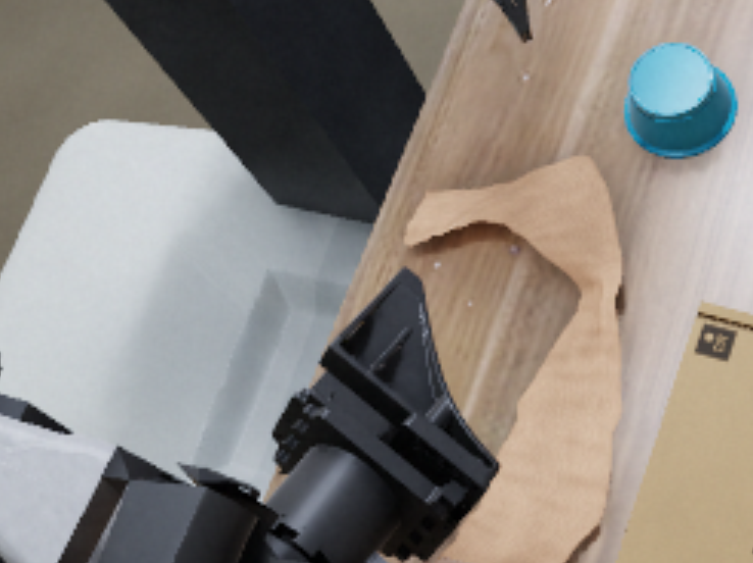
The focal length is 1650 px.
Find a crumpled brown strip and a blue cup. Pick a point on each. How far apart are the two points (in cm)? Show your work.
Crumpled brown strip: at (543, 439), depth ≈ 102.9 cm
Blue cup: at (674, 99), depth ≈ 107.2 cm
Gap across the image ≈ 22.9 cm
Depth gap = 107.2 − 102.9 = 4.3 cm
Straight-line distance = √(gap across the image² + depth gap²) = √(22.9² + 4.3²) = 23.3 cm
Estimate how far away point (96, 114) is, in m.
2.38
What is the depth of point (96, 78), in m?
2.41
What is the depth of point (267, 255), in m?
1.74
